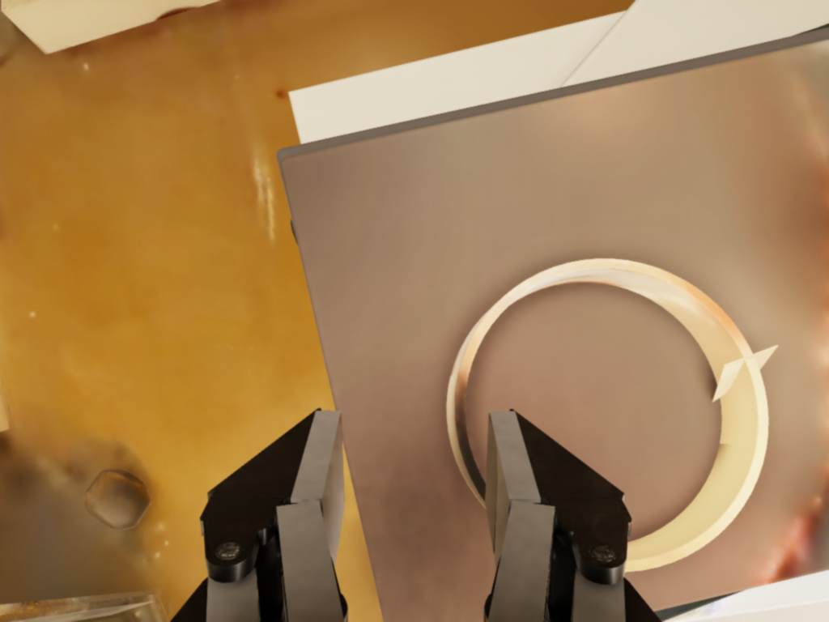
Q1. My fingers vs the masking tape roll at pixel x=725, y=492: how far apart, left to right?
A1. right by 10.1 cm

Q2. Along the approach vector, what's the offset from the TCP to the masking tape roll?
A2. 4.6 cm

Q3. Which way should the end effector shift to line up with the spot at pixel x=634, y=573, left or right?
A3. right

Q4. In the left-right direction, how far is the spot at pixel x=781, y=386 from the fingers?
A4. right by 13.0 cm

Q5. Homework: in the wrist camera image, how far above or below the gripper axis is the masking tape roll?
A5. down by 4.0 cm

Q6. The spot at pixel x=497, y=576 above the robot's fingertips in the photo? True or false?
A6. false

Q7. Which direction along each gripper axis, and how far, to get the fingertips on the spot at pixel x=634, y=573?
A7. right by 7.5 cm, then down by 7.3 cm, then forward by 4.7 cm

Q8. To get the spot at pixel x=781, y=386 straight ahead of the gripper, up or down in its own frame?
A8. down

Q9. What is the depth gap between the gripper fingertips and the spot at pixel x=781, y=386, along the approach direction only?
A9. 7.6 cm

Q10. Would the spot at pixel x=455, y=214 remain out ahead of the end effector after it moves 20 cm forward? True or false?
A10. false

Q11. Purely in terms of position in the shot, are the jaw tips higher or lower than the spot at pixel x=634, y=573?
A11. higher

